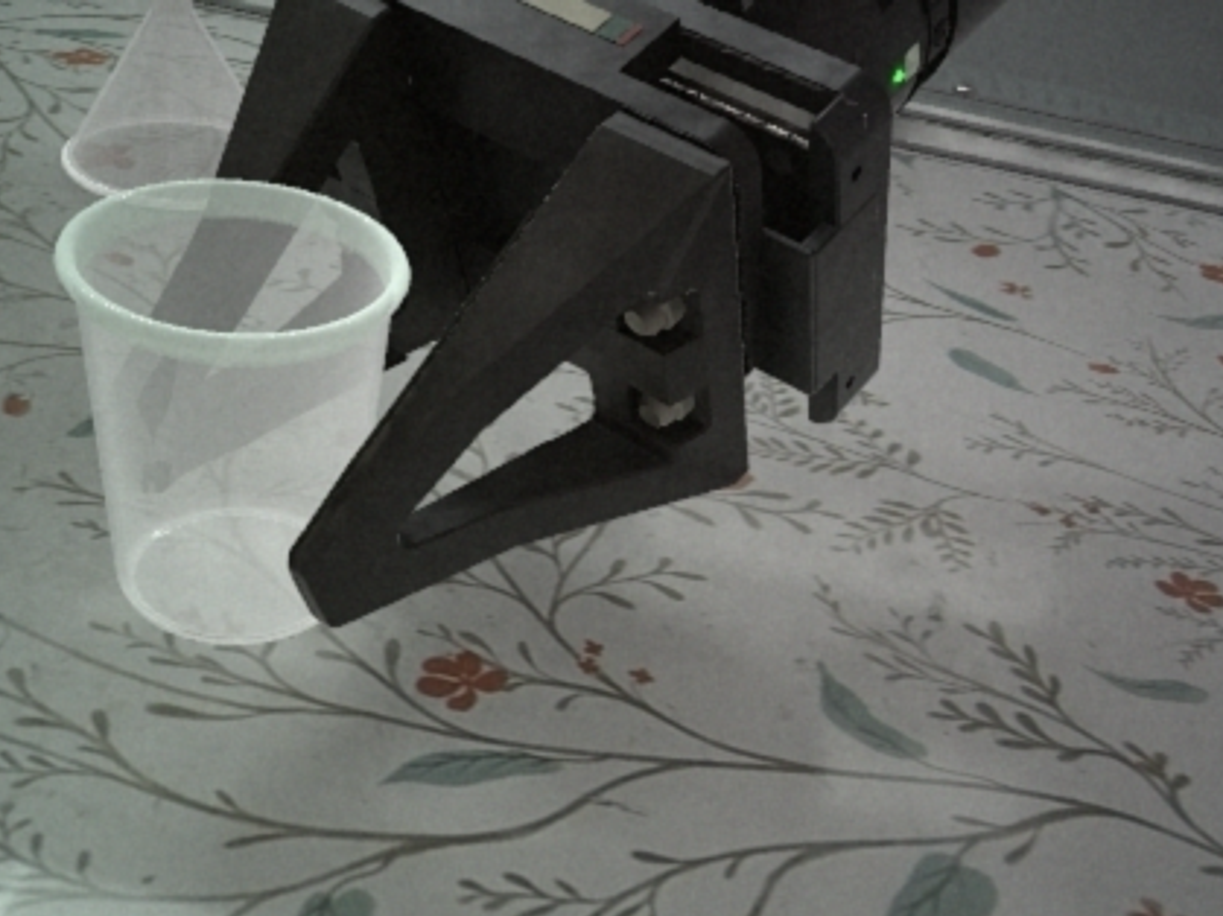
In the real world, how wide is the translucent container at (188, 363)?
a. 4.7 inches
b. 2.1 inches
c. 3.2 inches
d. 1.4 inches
d
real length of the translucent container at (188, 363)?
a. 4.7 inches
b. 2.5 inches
b
